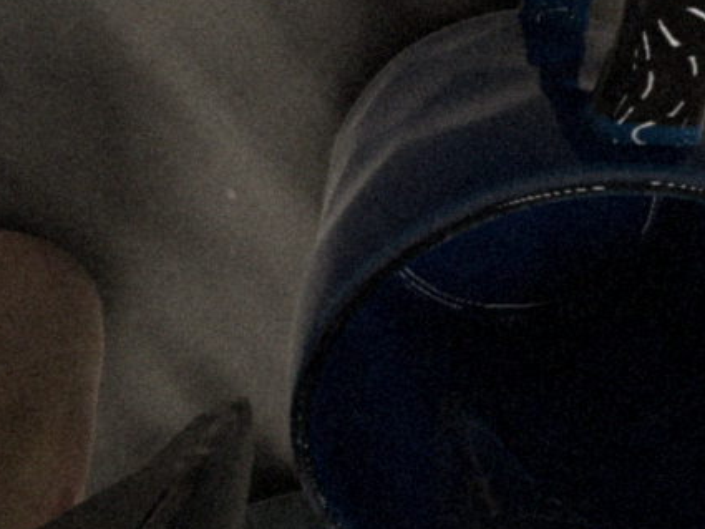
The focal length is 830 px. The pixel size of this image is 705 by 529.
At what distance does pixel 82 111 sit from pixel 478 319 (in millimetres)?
107

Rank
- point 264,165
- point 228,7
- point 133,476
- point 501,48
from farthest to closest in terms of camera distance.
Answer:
point 264,165
point 228,7
point 501,48
point 133,476

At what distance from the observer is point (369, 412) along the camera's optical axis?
0.539 feet

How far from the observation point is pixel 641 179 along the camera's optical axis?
0.333ft

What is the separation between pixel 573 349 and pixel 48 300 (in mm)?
121

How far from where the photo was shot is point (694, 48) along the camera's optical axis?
97 mm

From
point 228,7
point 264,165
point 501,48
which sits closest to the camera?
point 501,48

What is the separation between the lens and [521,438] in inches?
7.06

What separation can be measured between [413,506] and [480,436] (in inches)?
1.67

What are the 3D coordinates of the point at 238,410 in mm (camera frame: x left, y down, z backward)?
(18, 23, -133)

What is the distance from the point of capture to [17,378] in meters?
0.16

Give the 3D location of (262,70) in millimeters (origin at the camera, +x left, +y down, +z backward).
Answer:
(20, -43, -185)

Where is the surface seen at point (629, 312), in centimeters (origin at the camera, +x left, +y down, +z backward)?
(-6.5, 1.1, -19.4)

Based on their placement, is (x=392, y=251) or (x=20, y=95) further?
(x=20, y=95)

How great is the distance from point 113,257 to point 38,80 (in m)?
0.05

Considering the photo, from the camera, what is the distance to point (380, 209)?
0.12 m

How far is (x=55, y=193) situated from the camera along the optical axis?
0.667 ft

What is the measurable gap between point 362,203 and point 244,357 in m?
0.12

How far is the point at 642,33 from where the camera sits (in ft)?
0.32

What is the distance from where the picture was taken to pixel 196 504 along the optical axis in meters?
0.10

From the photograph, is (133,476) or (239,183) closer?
(133,476)

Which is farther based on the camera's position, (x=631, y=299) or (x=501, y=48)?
(x=631, y=299)

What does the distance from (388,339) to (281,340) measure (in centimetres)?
4.8
